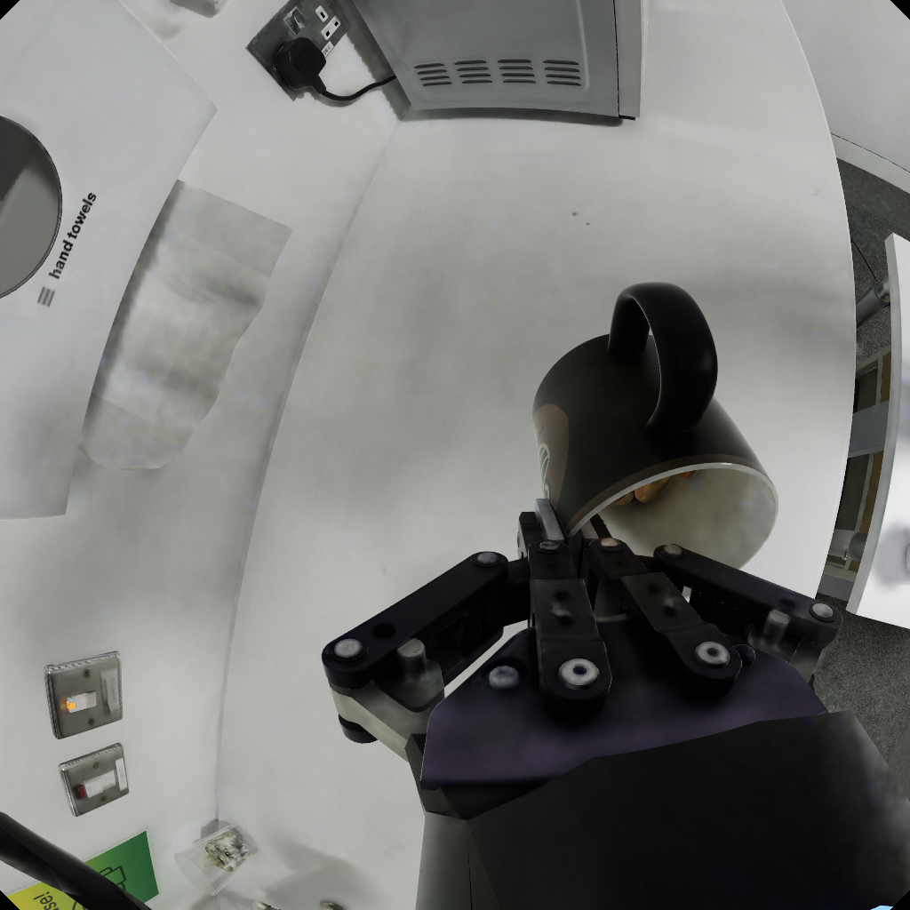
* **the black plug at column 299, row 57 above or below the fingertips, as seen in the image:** Above
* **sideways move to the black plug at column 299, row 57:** Left 19.4 centimeters
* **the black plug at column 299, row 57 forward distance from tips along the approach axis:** 19.9 centimeters
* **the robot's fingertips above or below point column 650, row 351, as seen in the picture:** Below
